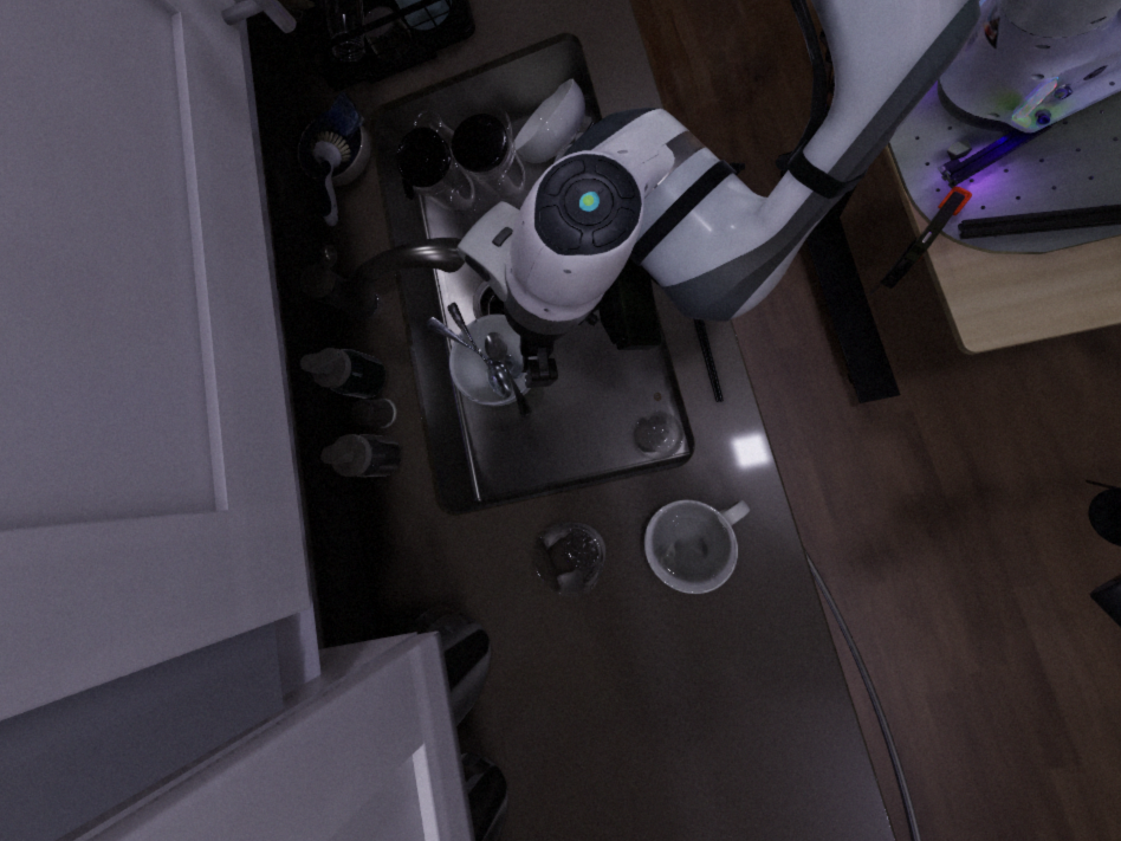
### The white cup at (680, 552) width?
11.1cm

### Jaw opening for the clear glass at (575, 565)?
9.0cm

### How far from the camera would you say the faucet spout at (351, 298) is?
95.3cm

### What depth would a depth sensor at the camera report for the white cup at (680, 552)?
81.0cm

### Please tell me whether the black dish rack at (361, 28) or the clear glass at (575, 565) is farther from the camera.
the black dish rack

